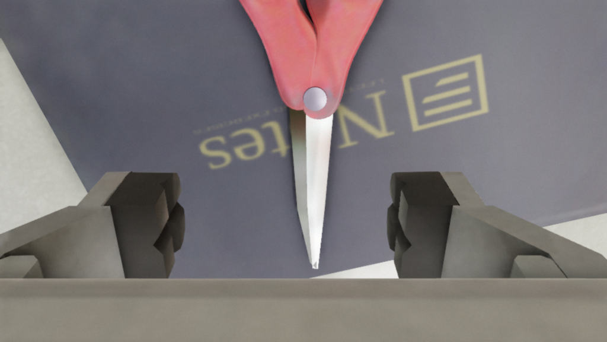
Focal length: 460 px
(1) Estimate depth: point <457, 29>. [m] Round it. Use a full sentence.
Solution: Point <457, 29> sits 0.19 metres from the camera.
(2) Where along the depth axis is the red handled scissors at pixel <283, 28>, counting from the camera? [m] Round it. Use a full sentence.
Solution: The picture puts the red handled scissors at pixel <283, 28> at a depth of 0.18 metres.
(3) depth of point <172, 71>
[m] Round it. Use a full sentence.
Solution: The depth of point <172, 71> is 0.20 metres.
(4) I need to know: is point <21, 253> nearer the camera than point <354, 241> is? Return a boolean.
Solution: true
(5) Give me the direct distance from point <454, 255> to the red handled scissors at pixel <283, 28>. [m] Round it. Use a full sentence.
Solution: The distance from point <454, 255> to the red handled scissors at pixel <283, 28> is 0.12 metres.
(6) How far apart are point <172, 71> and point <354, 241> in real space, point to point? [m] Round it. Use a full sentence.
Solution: The real-world distance between point <172, 71> and point <354, 241> is approximately 0.12 metres.
